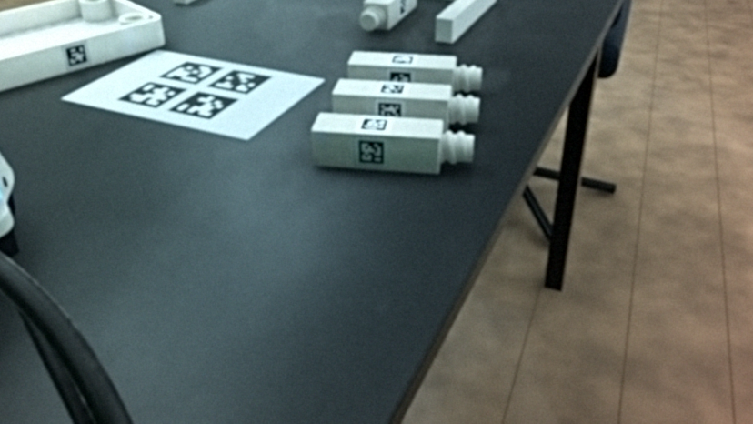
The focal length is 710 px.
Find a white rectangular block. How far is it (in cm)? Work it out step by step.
Pixel: (343, 146)
Endpoints: (312, 138), (472, 149)
Size in the image = √((472 - 312)² + (149 - 138)²) = 160 px
Real size ≈ 12.5 cm
Depth = focal length × real size / size in the image = 710 × 12.5 / 160 = 55.5 cm
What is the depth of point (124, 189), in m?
0.539
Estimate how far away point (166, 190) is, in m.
0.538
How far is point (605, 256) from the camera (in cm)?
166.8
